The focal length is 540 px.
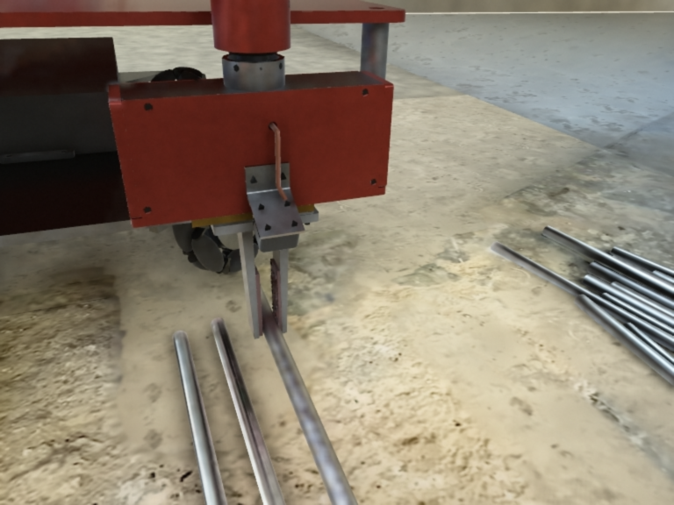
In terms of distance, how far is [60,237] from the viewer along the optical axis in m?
0.371

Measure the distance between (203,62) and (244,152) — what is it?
1.488m

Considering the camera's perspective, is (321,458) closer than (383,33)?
Yes

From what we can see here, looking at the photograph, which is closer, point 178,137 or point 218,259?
point 178,137

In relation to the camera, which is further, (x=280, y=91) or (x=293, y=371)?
(x=293, y=371)

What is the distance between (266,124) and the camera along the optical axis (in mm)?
313

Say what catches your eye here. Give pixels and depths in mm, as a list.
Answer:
- silver metal rod [338, 495]: 274 mm

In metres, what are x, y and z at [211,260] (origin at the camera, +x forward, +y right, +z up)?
(0.494, -0.115, -0.008)

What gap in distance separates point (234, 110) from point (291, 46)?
1828mm

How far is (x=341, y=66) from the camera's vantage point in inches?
65.79

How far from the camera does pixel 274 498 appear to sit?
0.323 meters

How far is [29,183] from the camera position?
0.437m

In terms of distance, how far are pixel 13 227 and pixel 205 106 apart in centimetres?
17.6

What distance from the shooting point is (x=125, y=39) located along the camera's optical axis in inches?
80.38

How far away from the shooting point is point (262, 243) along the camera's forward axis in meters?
0.317

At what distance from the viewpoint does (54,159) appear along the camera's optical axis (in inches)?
19.22

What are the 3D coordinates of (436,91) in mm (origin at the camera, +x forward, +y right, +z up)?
(1385, 255, 412)

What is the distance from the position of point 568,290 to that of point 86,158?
1.567 feet
